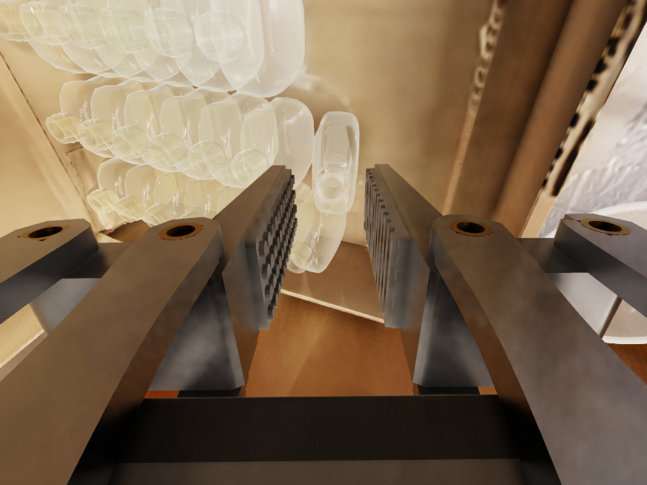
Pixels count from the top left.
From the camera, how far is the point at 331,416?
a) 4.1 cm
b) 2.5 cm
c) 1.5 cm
b
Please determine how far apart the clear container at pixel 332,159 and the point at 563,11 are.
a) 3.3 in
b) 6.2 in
a
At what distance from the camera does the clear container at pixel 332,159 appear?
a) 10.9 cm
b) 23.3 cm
a
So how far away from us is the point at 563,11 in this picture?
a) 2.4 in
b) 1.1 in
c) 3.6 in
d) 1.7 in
c
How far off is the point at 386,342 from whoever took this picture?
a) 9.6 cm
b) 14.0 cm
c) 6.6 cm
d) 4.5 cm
b
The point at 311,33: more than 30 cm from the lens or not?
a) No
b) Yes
a
